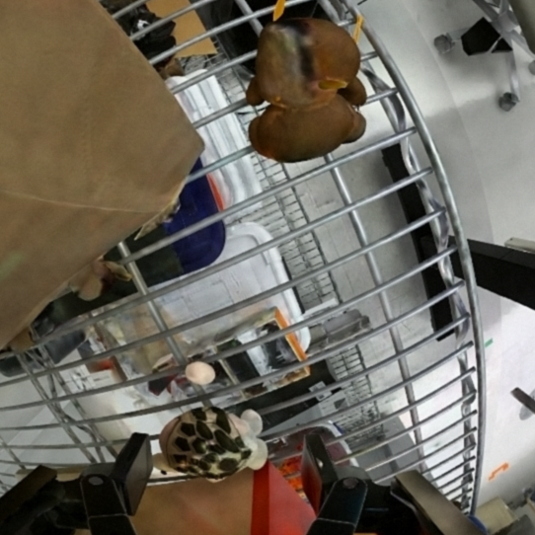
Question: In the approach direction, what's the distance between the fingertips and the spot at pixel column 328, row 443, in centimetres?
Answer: 1.9cm.

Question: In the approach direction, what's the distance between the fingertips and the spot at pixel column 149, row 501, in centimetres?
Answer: 1.2cm.

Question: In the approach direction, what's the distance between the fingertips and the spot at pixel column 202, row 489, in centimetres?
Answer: 1.0cm.

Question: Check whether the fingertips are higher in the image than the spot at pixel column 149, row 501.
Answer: Yes.

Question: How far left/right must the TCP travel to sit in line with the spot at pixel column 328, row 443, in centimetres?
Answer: Right 5.6cm.

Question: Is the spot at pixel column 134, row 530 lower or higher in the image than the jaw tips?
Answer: Lower.

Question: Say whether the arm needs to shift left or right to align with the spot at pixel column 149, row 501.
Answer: Left.

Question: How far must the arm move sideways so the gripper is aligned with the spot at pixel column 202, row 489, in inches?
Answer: Left 0.6in.

